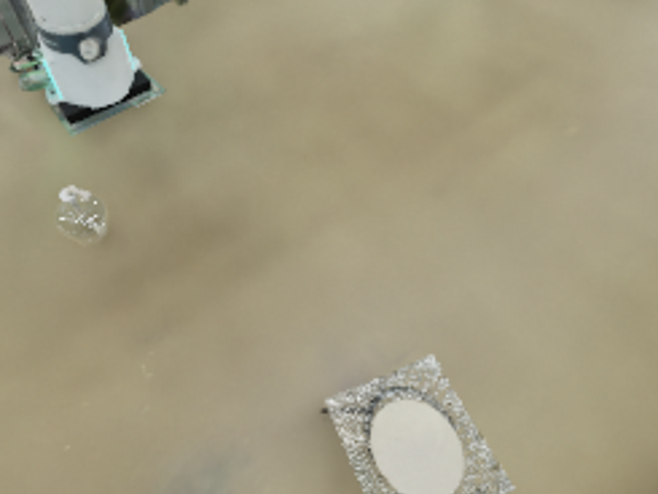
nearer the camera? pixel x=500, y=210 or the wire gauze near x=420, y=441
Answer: The wire gauze near x=420, y=441
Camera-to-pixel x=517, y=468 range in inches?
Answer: 21.8 inches
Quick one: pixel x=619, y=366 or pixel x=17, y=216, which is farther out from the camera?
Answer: Pixel x=619, y=366
